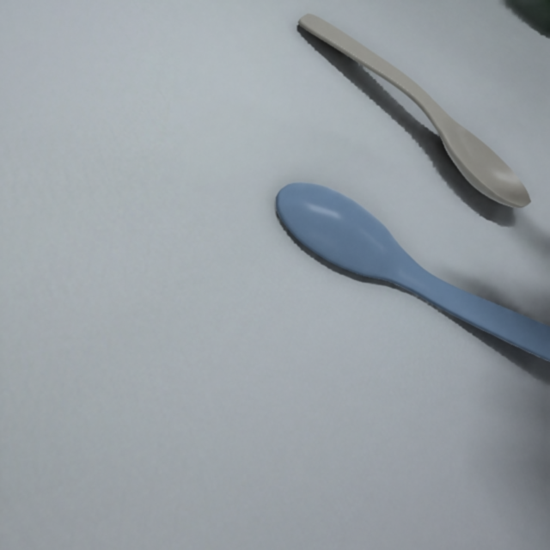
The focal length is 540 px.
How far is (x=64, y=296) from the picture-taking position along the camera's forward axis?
0.572 ft

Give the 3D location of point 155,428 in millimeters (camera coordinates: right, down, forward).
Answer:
(-38, 48, 170)

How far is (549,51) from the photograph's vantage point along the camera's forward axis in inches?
15.72

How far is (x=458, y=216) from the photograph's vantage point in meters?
0.28

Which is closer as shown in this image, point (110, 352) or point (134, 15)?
point (110, 352)

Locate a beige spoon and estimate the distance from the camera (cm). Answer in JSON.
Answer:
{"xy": [485, 174], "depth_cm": 29.3}

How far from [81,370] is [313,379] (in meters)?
0.08

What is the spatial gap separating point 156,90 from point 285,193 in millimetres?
69

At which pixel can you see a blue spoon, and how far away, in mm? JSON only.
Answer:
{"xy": [337, 239], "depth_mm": 220}

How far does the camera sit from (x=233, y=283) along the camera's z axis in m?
0.20

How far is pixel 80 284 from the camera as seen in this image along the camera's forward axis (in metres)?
0.18

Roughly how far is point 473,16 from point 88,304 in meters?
0.34

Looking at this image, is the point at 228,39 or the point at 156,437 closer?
the point at 156,437

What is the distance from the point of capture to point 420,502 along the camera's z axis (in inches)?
7.85

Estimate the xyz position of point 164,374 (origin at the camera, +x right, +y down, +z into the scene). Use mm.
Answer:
(-37, 33, 178)

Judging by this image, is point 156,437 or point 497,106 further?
point 497,106

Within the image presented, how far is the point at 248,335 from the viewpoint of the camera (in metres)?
0.20

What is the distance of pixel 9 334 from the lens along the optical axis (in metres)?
0.16

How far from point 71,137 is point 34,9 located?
6.1cm
